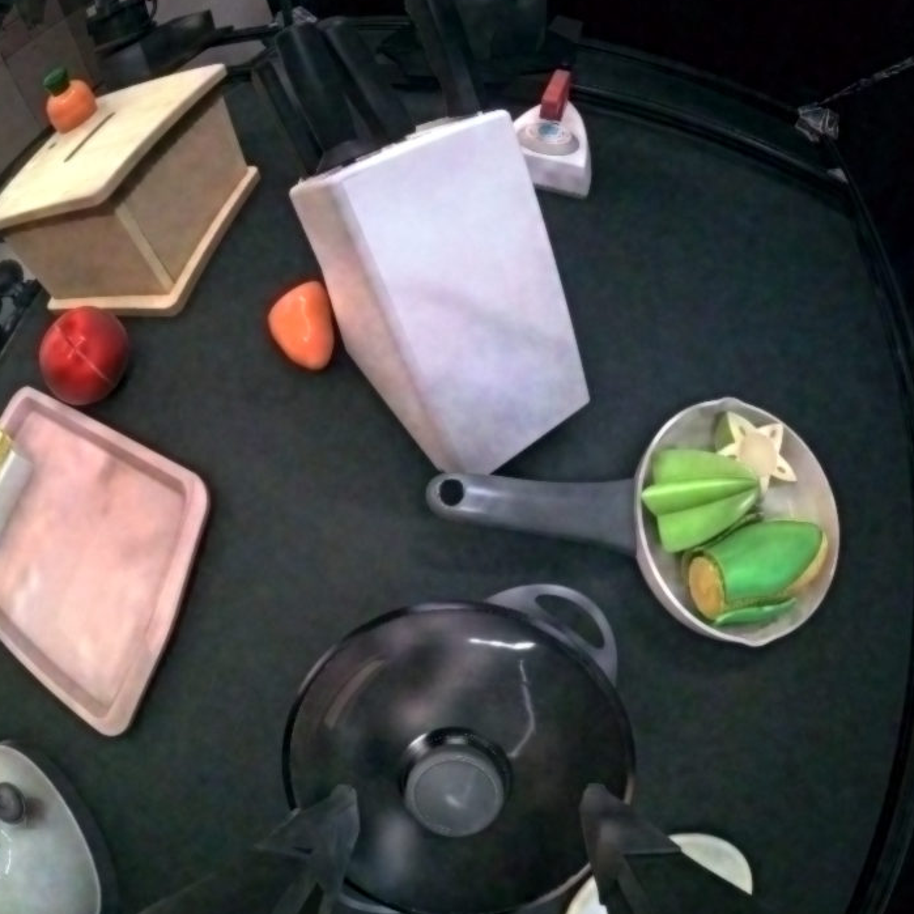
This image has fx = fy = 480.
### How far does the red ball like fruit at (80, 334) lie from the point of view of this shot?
It's about 19.3 centimeters away.

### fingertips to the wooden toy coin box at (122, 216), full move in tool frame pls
The wooden toy coin box at (122, 216) is 19.8 centimeters left, 18.3 centimeters up and 15.0 centimeters forward.

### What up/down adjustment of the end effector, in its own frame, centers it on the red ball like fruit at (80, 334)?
The up/down offset of the red ball like fruit at (80, 334) from the tool axis, in the gripper's frame, is 11.8 centimeters up.

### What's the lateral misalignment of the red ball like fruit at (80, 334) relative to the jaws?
I'd say 22.0 centimeters left.

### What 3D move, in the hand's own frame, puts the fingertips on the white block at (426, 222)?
In the end effector's own frame, reaching the white block at (426, 222) takes a move of 1.4 centimeters left, 13.9 centimeters up and 8.8 centimeters forward.

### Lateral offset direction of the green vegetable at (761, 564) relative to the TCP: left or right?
I'm going with right.

